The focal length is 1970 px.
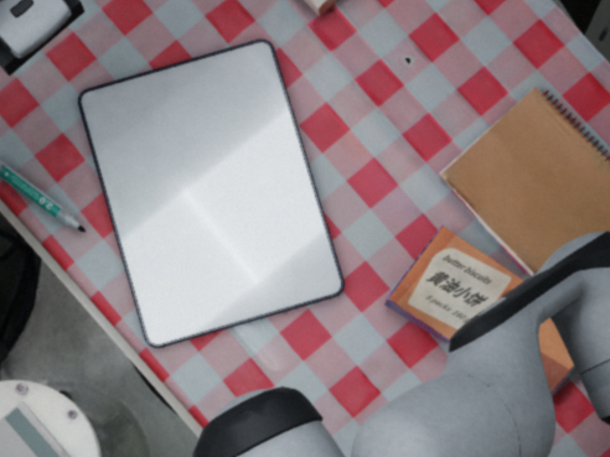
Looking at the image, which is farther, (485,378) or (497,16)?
(497,16)

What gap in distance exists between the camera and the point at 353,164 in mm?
2193

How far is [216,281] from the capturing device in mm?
2167

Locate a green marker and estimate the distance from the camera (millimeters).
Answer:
[4,174], 2179 millimeters

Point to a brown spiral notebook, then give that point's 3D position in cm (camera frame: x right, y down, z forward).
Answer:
[544,155], at (26.4, -8.1, 218.0)

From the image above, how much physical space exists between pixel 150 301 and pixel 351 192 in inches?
9.94

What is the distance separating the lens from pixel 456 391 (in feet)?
5.092

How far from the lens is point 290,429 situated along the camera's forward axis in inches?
60.25

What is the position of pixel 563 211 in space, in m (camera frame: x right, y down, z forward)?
(0.283, -0.019, 2.170)

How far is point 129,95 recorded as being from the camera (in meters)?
2.202

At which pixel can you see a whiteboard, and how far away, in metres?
[265, 247], 2.173 metres

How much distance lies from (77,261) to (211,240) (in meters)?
0.150

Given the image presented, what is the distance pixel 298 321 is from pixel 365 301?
0.077 metres

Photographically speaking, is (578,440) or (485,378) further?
(578,440)

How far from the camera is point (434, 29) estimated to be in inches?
87.25

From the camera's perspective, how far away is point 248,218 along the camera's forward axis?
217.9 cm

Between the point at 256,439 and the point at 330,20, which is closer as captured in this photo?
the point at 256,439

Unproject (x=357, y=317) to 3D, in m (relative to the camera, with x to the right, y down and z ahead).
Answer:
(0.058, 0.098, 2.165)

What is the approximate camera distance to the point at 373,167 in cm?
219.1

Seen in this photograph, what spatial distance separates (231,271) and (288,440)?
2.157 feet
